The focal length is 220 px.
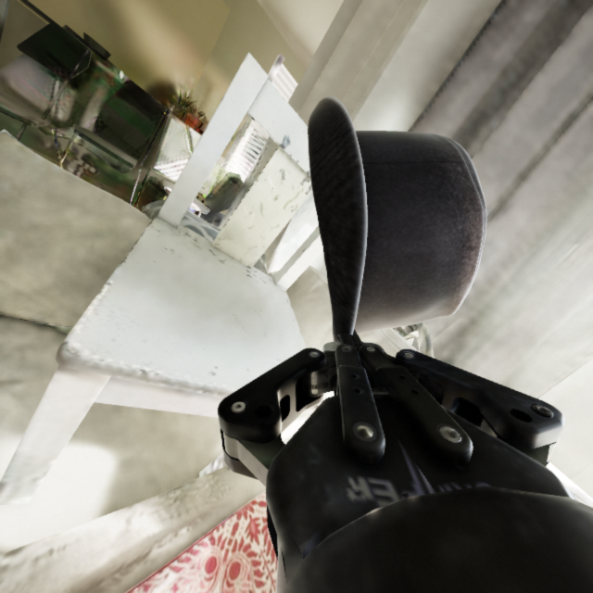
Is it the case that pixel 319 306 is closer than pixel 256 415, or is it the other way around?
pixel 256 415

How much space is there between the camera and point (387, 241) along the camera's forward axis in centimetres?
12.2

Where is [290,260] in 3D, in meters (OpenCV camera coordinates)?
(-0.012, -0.073, 0.460)

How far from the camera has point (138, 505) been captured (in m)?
0.263

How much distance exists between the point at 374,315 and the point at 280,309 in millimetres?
250

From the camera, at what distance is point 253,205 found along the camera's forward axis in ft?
1.222

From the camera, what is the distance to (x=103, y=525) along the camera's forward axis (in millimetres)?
235

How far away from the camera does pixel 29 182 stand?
0.414m

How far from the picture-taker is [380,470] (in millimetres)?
63

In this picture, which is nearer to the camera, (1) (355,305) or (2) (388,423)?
(2) (388,423)

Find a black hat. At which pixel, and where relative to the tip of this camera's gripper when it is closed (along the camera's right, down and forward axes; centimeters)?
(432,205), offset (4.0, -7.8, -4.7)

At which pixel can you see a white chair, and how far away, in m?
[170,298], 0.238 m

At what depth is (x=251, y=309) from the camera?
33.2cm

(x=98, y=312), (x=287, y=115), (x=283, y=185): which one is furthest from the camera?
(x=283, y=185)

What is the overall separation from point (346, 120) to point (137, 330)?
209 millimetres

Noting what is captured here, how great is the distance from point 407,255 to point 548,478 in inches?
3.92

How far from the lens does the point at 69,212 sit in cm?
43.4

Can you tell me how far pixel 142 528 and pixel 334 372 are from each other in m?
0.308

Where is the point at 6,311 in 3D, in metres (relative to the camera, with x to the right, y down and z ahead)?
(-0.477, 0.025, 0.368)
